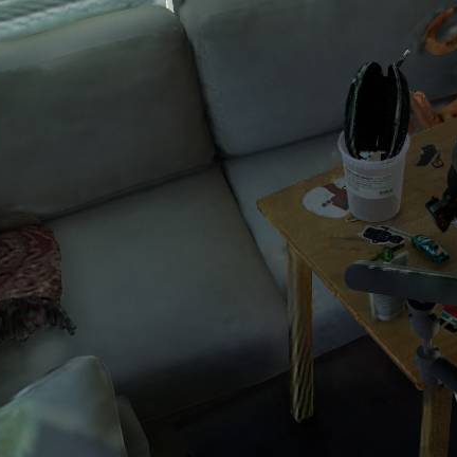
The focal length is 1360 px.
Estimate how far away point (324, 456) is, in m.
2.578
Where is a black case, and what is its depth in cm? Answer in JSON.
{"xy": [372, 95], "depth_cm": 220.6}
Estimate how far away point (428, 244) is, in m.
2.176
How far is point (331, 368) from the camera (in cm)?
274.6
